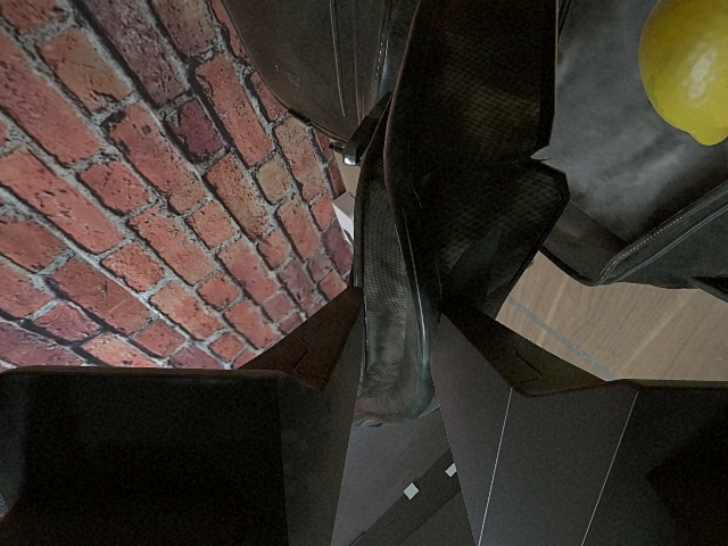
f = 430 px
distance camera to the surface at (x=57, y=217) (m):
0.594
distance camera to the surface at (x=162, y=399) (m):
0.038
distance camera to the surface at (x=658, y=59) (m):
0.181
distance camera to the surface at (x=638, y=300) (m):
0.443
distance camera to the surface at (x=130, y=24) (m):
0.518
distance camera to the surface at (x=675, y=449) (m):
0.040
